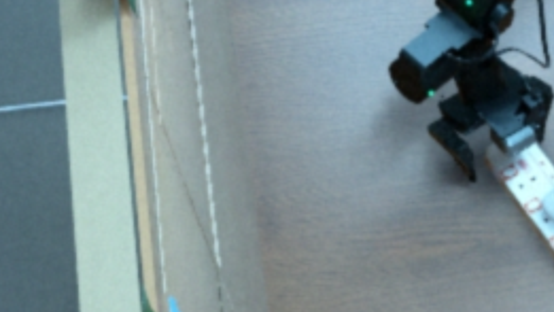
The z-distance from the camera to the spot at [189, 130] is 1.19 m.
The estimated depth of the spot at [68, 264] from the camera is 2.53 m.
The estimated depth of the spot at [266, 139] from the camera is 1.76 m.
Of the spot at [289, 109] and the spot at [9, 274], the lower depth value goes to the spot at [289, 109].
Along the camera's viewing axis, the spot at [478, 289] is 1.63 m out.
The spot at [535, 196] lies at roughly 1.65 m from the camera.
